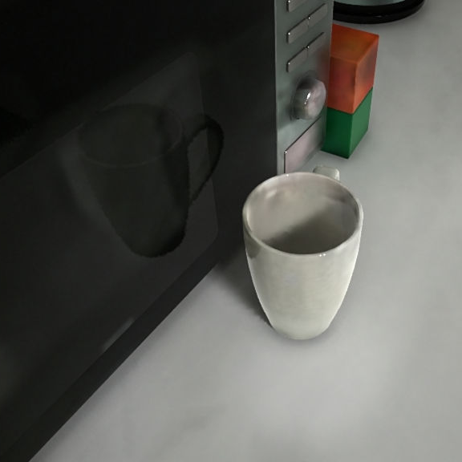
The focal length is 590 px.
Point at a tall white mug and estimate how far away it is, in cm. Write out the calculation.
Position in the image: (300, 245)
Edge pixels: (290, 172), (327, 327)
Apparent size = √((327 − 290)² + (327 − 172)²) = 159 px
Real size ≈ 10.7 cm
Depth = focal length × real size / apparent size = 590 × 10.7 / 159 = 39.7 cm
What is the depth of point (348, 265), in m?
0.35
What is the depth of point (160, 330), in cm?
40.8
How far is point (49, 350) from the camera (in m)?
0.30
